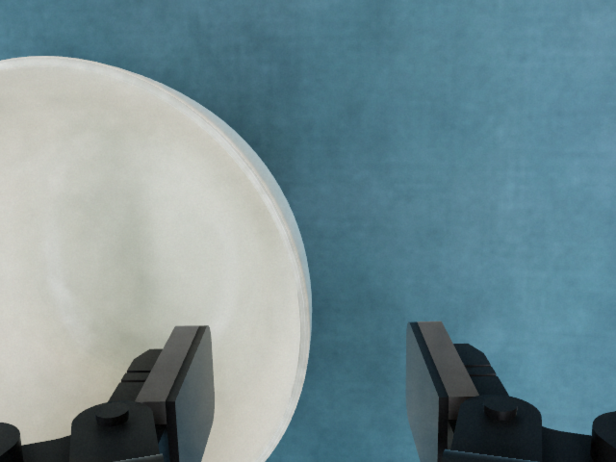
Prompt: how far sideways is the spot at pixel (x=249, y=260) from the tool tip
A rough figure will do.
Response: 2 cm to the left

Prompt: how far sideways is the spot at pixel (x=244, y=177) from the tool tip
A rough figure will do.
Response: 2 cm to the left

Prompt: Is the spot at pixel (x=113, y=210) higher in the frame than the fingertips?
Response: yes

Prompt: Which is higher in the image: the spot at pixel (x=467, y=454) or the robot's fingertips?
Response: the robot's fingertips

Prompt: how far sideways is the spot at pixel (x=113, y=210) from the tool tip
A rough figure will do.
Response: 6 cm to the left

